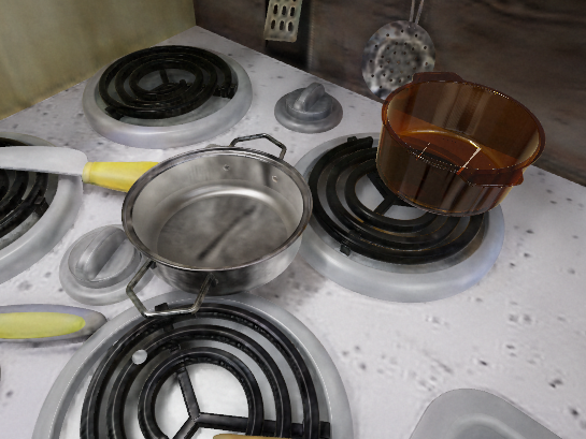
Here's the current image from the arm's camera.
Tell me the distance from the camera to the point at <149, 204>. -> roughly 23.5 cm
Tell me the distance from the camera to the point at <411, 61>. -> roughly 29.5 cm
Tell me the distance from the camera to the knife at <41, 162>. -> roughly 25.3 cm
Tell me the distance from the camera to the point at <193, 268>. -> roughly 18.0 cm
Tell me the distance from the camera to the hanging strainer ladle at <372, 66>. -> roughly 30.9 cm
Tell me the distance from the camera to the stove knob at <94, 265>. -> roughly 21.0 cm
